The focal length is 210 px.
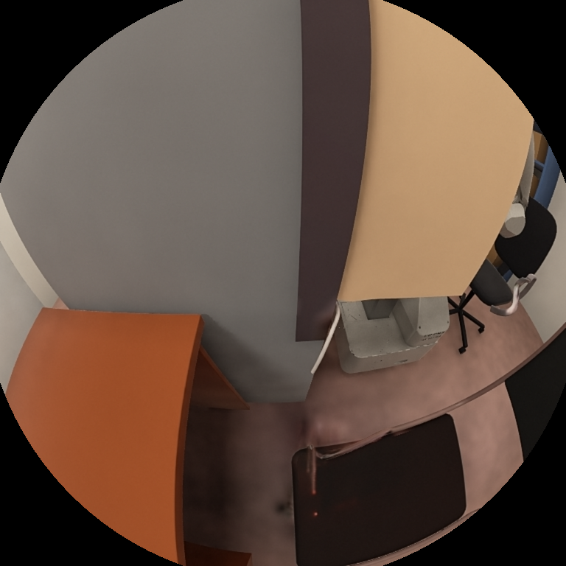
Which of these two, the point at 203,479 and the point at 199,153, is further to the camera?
the point at 203,479

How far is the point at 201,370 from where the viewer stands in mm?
465

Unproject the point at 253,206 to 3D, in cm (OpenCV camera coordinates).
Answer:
(-3.4, -8.6, 22.1)

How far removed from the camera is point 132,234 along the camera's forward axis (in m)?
0.231

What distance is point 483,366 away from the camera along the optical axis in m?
0.844

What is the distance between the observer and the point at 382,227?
275 millimetres

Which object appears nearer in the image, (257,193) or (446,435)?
(257,193)

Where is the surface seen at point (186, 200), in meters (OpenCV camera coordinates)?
(-0.112, -0.095, 0.208)

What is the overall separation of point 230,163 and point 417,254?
1.065 ft

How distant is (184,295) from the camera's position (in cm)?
32.2

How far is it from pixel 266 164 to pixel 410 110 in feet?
0.634

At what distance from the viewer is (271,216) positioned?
230mm

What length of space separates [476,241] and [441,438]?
57.6 centimetres

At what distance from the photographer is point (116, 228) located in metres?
0.219

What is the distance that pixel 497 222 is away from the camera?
0.237m

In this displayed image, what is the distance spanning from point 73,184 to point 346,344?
1.000m

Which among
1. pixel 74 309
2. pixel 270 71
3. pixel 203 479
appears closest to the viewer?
pixel 270 71
